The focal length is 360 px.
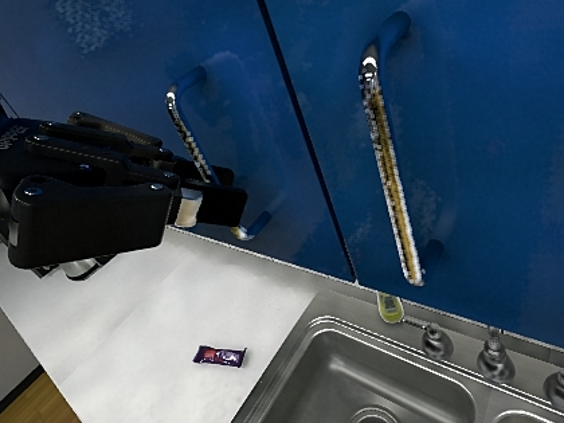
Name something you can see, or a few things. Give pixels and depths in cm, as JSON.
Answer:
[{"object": "purple snack bar", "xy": [207, 353], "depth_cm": 92.5}]

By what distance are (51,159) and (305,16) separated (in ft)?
0.40

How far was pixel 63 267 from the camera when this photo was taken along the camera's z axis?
141.2 centimetres

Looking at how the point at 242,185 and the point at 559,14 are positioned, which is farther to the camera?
the point at 242,185

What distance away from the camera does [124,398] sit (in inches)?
36.44

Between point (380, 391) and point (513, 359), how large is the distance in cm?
29.3

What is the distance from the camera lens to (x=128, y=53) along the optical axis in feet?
0.69

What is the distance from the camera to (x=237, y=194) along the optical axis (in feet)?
0.62

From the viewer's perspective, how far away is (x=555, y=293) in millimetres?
154

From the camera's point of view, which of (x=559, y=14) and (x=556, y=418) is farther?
(x=556, y=418)

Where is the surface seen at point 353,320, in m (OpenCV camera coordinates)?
(0.168, 0.255, 0.882)

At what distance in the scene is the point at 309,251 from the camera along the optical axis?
9.53 inches

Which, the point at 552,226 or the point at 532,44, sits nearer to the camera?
the point at 532,44

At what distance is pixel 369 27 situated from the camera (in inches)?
4.76

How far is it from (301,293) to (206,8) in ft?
2.98

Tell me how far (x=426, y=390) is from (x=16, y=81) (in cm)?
90.0

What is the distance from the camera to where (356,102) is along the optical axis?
0.14m

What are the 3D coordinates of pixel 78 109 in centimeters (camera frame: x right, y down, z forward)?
(-18.8, -9.5, 31.1)
